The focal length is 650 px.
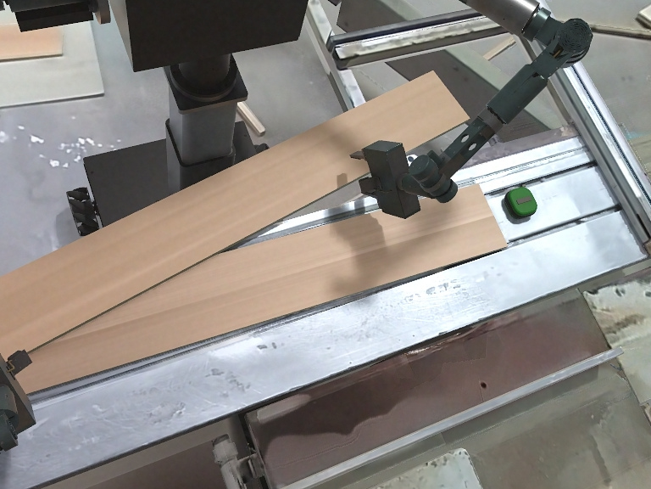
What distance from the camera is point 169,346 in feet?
4.17

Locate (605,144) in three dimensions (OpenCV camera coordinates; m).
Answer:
(0.705, -0.251, 1.624)

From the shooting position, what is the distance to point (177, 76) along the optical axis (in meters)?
1.30

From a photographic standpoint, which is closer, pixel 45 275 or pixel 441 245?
pixel 45 275

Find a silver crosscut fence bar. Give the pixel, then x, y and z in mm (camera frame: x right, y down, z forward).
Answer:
[598, 136], at (694, -274, 1637)

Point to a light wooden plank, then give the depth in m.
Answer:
(42,294), 1.247 m

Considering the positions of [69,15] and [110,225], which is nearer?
[69,15]

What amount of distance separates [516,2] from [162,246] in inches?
32.41

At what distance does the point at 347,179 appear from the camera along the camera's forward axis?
58.06 inches

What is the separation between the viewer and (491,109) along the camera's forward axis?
1.16 m

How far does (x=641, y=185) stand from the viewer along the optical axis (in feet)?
5.26

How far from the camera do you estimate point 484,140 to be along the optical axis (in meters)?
1.15

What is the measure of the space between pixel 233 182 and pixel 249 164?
0.197 ft

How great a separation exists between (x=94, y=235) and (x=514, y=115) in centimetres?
84.6

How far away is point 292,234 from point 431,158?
1.292 feet

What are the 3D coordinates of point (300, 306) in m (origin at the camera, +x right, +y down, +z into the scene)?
(-0.053, 0.131, 1.356)

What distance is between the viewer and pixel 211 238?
4.453 ft

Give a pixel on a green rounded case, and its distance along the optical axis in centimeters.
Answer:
(523, 202), 153.6 centimeters

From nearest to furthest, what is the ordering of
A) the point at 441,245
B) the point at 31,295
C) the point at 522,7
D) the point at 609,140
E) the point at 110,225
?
the point at 522,7
the point at 31,295
the point at 110,225
the point at 441,245
the point at 609,140

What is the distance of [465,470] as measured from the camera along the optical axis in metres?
1.26
